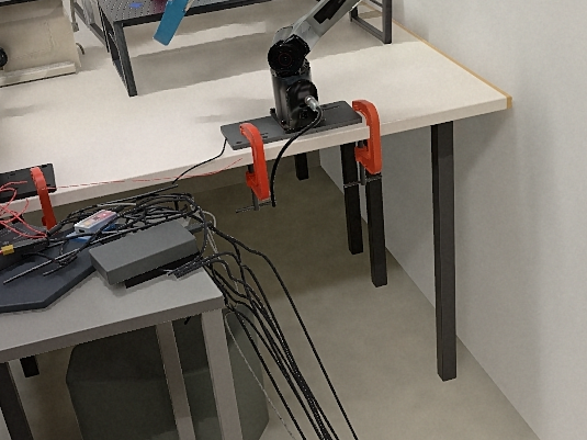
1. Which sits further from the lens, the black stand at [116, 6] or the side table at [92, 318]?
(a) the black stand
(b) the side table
(a)
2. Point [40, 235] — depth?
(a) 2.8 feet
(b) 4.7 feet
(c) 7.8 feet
(b)
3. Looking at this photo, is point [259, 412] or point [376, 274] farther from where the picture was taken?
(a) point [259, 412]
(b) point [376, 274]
(b)
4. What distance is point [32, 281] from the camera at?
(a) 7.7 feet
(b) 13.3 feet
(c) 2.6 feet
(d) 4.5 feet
(d)
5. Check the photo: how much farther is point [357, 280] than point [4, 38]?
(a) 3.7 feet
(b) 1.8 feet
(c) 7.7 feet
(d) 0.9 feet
(b)
